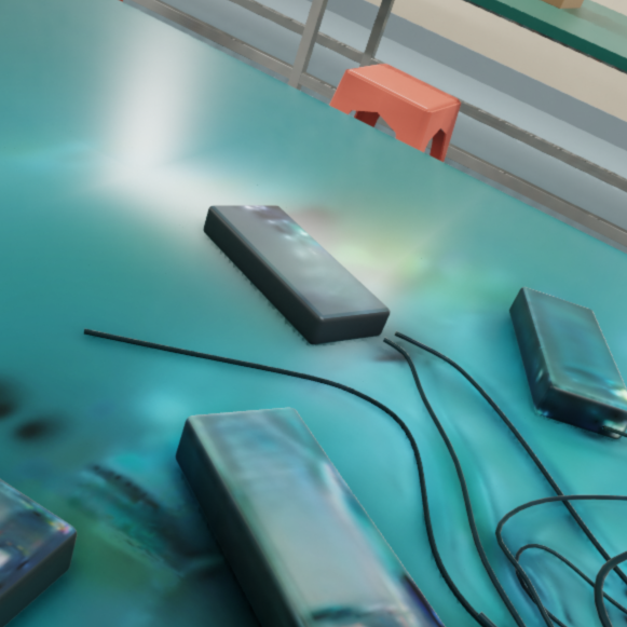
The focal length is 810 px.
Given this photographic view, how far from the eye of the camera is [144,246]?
58.1 cm

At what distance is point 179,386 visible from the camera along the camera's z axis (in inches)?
18.05

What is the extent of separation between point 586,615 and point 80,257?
1.240ft

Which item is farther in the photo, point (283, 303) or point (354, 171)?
point (354, 171)

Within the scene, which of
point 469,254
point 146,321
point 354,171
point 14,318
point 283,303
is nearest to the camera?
point 14,318

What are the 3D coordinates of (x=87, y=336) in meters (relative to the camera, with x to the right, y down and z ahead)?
(-0.131, 0.014, 0.471)

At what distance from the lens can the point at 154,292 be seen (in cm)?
53.4

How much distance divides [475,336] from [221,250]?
0.205 meters

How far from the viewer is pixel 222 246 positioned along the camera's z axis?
23.82 inches

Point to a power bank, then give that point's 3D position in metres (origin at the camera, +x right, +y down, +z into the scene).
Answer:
(245, 464), at (-0.032, 0.071, 0.374)

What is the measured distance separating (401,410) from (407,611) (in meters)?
0.194

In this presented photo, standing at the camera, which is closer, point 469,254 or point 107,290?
point 107,290

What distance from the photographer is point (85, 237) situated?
565mm

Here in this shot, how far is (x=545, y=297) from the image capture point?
0.667 metres

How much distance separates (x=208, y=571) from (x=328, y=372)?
0.193 metres

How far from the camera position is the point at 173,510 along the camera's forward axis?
37.6 centimetres

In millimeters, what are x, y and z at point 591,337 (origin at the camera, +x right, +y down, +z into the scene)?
(216, 19, 631)

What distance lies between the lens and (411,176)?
35.36 inches
